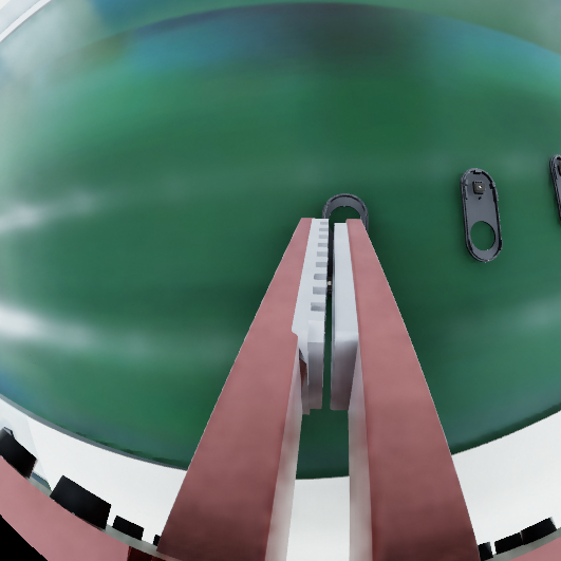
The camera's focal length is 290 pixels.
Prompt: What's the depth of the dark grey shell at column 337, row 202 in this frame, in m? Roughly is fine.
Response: 0.09 metres.

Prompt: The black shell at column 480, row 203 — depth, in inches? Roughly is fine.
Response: 3 inches.

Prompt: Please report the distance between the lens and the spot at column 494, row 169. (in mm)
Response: 78 millimetres.

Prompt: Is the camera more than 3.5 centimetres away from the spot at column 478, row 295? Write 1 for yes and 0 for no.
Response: 1

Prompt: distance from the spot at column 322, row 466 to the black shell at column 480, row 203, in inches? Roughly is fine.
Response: 4 inches.

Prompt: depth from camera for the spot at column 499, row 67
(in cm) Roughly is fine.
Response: 8 centimetres.

